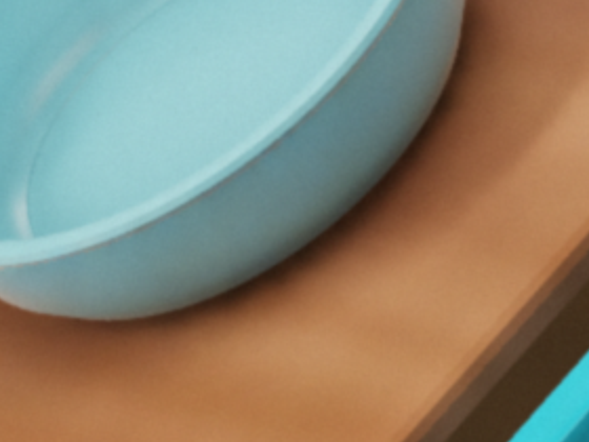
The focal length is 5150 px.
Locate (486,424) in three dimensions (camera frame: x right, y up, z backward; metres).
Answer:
(0.019, -0.020, -0.511)

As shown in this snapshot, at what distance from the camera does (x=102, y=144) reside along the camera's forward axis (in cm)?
56.6

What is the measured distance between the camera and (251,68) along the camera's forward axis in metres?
0.561

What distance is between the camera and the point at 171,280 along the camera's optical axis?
532mm

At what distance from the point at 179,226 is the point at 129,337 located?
0.072 ft

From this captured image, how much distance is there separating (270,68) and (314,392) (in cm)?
5.3

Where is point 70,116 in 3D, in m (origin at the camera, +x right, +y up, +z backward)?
(-0.025, 0.012, -0.574)

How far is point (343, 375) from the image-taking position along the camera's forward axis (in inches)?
20.37

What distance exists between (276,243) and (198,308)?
1.3 centimetres

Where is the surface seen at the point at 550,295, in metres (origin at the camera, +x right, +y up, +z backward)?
(0.025, -0.007, -0.512)

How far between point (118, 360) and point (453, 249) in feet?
0.133

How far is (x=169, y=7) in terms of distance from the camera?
579mm

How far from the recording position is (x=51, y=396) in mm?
543

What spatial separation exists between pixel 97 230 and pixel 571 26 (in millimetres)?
55

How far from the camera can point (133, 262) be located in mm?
529

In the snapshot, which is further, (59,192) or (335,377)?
(59,192)

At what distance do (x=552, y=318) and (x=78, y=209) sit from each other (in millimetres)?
69

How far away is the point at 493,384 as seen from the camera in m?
0.510

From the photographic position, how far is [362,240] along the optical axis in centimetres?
53.2
